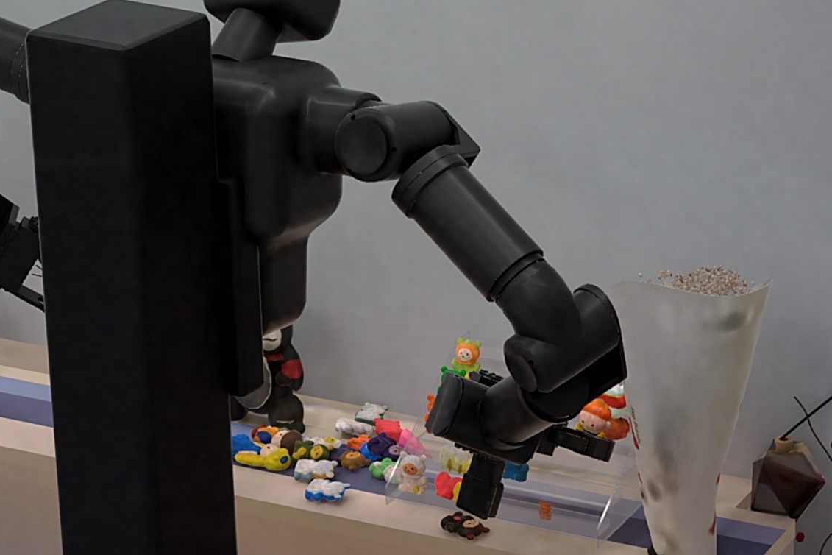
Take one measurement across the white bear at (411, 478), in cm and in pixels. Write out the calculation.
True size ≈ 5.1 cm
Endpoints: (410, 492), (415, 455)
Size in pixels = √((415 − 410)² + (492 − 455)²) = 37 px
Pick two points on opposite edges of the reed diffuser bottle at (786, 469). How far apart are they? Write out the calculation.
True size ≈ 9.2 cm
Endpoints: (762, 451), (817, 493)
Size in pixels = √((817 − 762)² + (493 − 451)²) = 69 px
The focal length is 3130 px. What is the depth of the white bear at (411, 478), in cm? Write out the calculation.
Depth = focal length × true size ÷ size in pixels = 3130 × 5.1 ÷ 37 = 431.4 cm
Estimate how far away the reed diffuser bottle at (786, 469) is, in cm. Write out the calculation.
Depth = focal length × true size ÷ size in pixels = 3130 × 9.2 ÷ 69 = 417.3 cm
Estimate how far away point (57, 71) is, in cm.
345.7
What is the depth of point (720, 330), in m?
3.73
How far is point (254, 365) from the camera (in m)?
3.67
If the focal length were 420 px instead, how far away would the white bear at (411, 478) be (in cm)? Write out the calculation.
Depth = focal length × true size ÷ size in pixels = 420 × 5.1 ÷ 37 = 57.9 cm
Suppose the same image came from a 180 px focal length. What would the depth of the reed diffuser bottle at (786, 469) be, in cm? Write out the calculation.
Depth = focal length × true size ÷ size in pixels = 180 × 9.2 ÷ 69 = 24.0 cm
